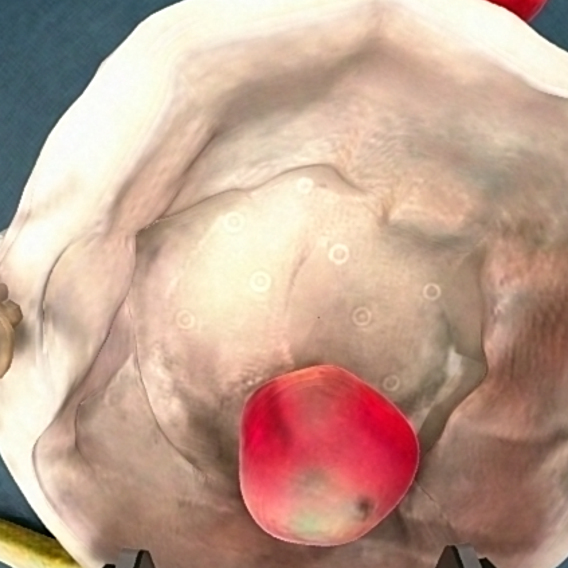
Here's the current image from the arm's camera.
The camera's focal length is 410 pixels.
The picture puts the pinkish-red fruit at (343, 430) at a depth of 14.2 cm.
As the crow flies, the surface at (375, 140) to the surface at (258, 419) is 10.5 cm.
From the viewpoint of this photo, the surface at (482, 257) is 15.3 cm away.
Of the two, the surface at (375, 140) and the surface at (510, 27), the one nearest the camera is the surface at (510, 27).
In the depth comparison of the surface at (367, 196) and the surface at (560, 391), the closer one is the surface at (560, 391).
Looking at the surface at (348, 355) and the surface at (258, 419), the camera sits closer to the surface at (258, 419).
